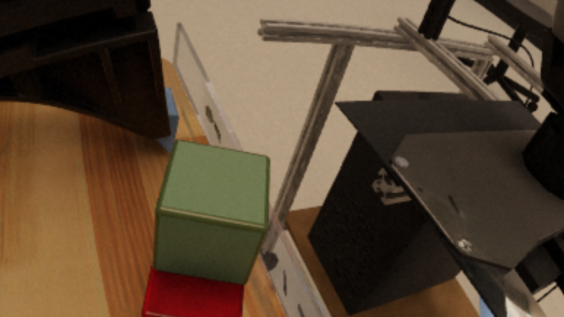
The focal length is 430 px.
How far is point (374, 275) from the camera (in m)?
0.546
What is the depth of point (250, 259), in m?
0.117
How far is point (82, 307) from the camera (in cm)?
17.3
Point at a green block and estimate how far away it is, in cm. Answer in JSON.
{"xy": [199, 181], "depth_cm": 11.4}
